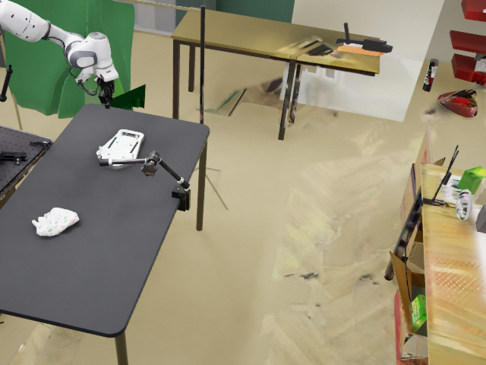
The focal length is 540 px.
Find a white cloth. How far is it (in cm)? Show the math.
Location: (60, 215)
Edge pixels: (36, 232), (71, 211)
Span in pixels = √((71 − 36)² + (232 − 211)²) = 41 px
Actual span ≈ 16.1 cm
Distance = focal length × actual span ÷ span in pixels = 540 × 16.1 ÷ 41 = 212.0 cm
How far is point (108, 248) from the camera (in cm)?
213.7
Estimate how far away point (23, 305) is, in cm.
190.7
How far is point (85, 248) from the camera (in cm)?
212.7
